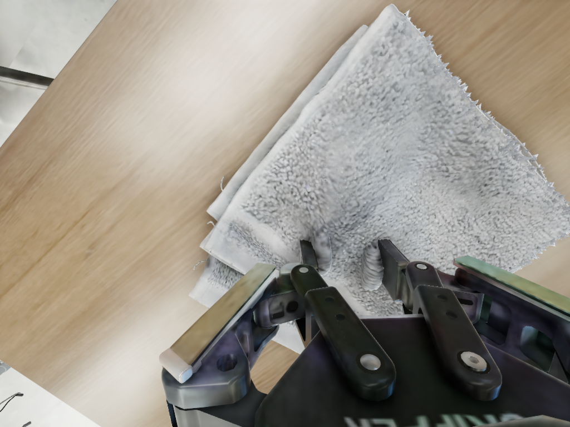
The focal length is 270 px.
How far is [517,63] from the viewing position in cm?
15.0

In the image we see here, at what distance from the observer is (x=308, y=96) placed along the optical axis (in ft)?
0.475

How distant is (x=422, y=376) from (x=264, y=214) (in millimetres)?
112

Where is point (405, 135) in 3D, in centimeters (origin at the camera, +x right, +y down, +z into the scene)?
(6.4, -4.1, 14.1)

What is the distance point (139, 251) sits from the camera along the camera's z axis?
18.6cm

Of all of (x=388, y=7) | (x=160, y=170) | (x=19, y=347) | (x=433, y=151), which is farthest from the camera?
(x=19, y=347)

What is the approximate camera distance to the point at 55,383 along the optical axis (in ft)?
0.730

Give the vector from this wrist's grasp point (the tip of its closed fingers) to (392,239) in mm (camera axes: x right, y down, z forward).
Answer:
(27, -8, -11)

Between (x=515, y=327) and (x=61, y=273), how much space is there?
0.857 ft

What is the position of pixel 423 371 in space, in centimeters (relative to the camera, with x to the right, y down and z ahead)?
(3.7, 4.2, 7.1)

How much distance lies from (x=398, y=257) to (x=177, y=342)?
0.348 feet

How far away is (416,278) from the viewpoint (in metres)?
0.110

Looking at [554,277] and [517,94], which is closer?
[517,94]

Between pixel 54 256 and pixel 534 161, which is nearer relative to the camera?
pixel 534 161

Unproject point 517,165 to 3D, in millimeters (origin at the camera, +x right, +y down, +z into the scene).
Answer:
(126, -26, 144)

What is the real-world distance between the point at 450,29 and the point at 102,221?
23.9 centimetres

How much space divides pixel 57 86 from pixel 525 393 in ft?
0.789

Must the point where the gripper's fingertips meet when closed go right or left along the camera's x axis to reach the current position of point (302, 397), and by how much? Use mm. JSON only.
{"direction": "left", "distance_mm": 32}

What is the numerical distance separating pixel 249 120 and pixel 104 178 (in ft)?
0.328

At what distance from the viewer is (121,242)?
184 mm

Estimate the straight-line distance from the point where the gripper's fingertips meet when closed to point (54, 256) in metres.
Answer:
0.199

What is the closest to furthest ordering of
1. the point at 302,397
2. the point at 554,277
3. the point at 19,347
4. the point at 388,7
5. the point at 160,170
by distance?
1. the point at 302,397
2. the point at 388,7
3. the point at 160,170
4. the point at 554,277
5. the point at 19,347

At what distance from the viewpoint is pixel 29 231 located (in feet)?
0.596

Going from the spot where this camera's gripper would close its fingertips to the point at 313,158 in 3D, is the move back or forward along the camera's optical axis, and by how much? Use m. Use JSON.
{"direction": "back", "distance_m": 0.030}

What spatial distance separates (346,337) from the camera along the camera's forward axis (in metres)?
0.075

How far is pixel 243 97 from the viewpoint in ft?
0.511
